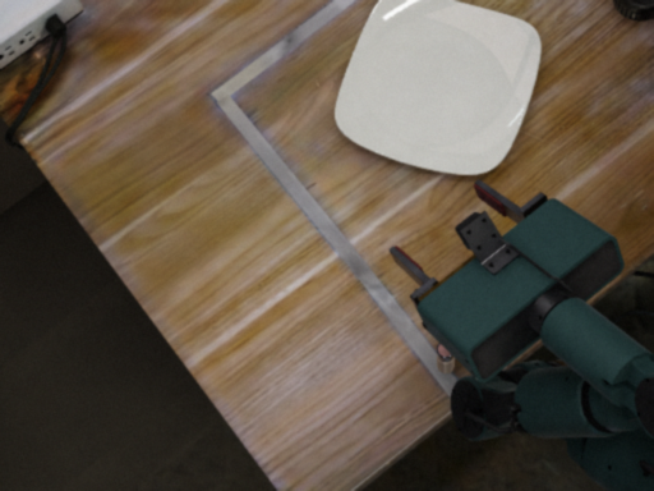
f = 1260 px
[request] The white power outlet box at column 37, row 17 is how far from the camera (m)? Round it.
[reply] ~1.5 meters
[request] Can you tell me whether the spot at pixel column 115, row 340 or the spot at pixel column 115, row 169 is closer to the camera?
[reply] The spot at pixel column 115, row 169
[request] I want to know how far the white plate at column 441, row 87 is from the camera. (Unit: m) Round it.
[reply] ~1.5 meters
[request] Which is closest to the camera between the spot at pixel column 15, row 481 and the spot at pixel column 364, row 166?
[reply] The spot at pixel column 364, row 166
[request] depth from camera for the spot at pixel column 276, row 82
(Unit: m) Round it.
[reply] ~1.5 meters
